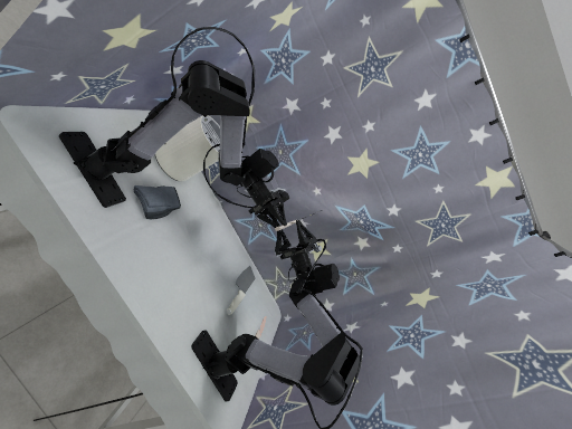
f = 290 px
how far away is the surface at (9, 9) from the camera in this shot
~152.4 centimetres
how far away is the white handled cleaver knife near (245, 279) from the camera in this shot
~112.4 centimetres
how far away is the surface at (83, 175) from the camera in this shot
~69.1 centimetres
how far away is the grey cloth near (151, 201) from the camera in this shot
~80.6 centimetres
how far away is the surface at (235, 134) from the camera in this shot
~67.6 centimetres
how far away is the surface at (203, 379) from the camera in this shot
~77.0 centimetres
